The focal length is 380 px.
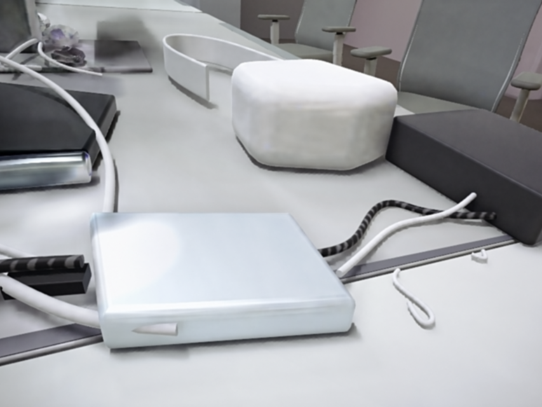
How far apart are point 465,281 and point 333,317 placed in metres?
0.094

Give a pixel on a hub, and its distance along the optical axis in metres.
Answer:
[272, 294], 0.161 metres

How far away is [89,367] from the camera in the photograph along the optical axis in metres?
0.153

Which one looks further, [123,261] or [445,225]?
[445,225]

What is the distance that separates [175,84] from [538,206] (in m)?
0.465

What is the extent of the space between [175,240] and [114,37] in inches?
32.59

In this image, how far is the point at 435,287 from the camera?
0.202 meters

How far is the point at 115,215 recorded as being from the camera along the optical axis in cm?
20.6

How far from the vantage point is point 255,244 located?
0.190m

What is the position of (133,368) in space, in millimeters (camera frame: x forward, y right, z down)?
(153, -54, 65)

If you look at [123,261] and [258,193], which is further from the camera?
[258,193]

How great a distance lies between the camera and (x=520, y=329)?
18.0cm

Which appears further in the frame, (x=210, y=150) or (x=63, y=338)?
(x=210, y=150)

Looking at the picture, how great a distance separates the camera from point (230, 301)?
156 mm

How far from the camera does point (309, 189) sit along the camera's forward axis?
293 millimetres

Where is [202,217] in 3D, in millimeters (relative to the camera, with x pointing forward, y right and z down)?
(209, -37, 7)

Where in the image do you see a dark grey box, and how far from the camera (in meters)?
(465, 162), 0.271 meters

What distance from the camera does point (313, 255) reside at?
7.28 inches

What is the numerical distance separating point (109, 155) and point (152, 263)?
0.153m

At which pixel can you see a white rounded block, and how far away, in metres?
(314, 108), 0.287 metres
